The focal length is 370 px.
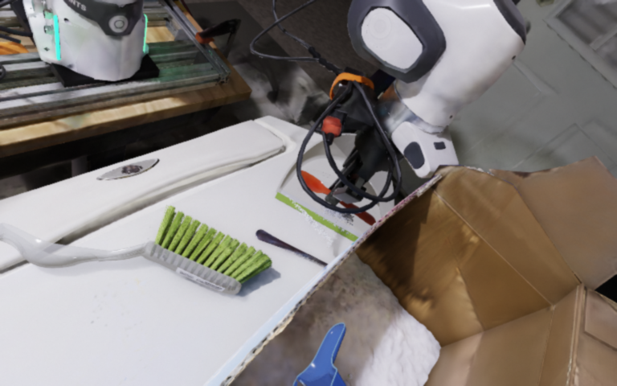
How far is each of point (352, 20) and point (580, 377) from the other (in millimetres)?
367

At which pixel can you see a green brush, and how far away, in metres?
(247, 270), 0.451 metres

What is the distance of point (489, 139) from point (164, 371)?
1.619 metres

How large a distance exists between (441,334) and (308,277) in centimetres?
18.8

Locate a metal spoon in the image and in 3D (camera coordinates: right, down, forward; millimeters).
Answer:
(271, 239), at (-53, 65, 531)

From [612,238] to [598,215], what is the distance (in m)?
0.020

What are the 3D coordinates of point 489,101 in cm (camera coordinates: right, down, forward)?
(77.1, -38.8, 159.3)

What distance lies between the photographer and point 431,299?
1.335 feet

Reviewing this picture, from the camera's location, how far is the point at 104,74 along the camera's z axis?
2.127ft

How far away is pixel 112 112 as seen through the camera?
2.249 feet

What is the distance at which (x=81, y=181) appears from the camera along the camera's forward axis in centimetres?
52.3

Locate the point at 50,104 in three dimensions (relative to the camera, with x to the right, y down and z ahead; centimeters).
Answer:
(-41.5, -14.3, 60.1)

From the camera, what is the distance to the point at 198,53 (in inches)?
32.72

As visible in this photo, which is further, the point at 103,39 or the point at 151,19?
the point at 151,19

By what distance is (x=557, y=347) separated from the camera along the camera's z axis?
27.5 cm

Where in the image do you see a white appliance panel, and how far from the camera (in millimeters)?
(105, 195), 494 millimeters

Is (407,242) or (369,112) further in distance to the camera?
(369,112)

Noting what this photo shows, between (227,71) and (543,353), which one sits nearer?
(543,353)

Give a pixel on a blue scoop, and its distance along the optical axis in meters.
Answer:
(330, 346), 0.338 meters

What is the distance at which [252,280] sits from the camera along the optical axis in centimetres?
48.6

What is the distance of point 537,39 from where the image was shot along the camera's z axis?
4.642 ft
